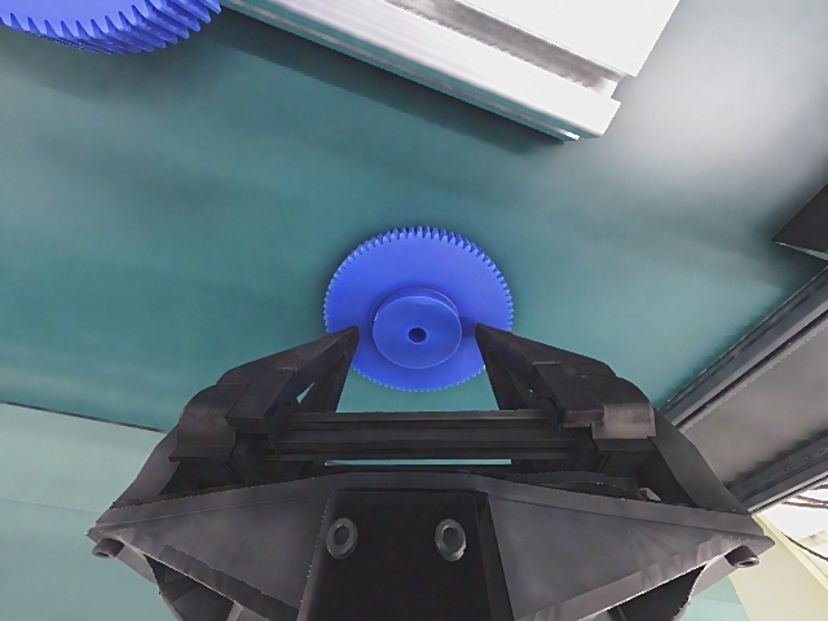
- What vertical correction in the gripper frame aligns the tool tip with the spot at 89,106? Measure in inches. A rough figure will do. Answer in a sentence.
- The gripper's vertical error to the spot at 89,106, expressed in its own frame, is 5 inches up.
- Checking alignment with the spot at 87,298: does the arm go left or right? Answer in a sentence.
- Compared with the jaws, the spot at 87,298 is off to the left.
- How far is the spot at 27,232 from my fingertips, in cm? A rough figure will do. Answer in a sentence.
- The distance from the fingertips to the spot at 27,232 is 25 centimeters.
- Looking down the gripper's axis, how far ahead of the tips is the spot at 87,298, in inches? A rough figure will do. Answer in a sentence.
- The remaining forward travel before the fingers are even with the spot at 87,298 is 1 inch.
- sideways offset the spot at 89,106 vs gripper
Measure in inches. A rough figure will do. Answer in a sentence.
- To be in line with the spot at 89,106, the fingertips should slide 6 inches to the left.
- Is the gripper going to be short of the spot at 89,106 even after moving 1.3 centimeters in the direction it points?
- yep
